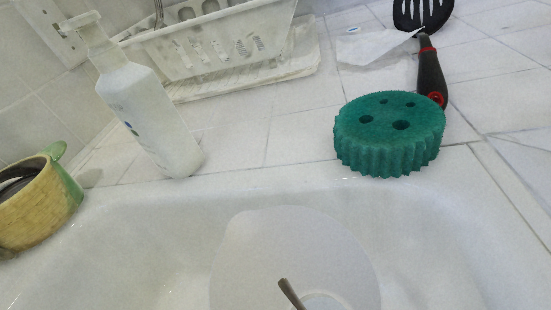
distance camera the yellow green container at 24,223
Give it in centimetres.
approx. 25.4cm

The green round scrubber at 384,126 or the surface at 163,278: which one is farther away from the camera?
the surface at 163,278

Depth of the crumpled paper towel at 373,48 from the viewer? Give it in centimetres.
approx. 42.0cm

How far would I have to move to get from the yellow green container at 24,223 to the surface at 72,187 in a straight line? Give it in centimetres.
approx. 6.2cm

between the surface at 72,187 and the white dish rack at 253,33 which is further from camera
the white dish rack at 253,33

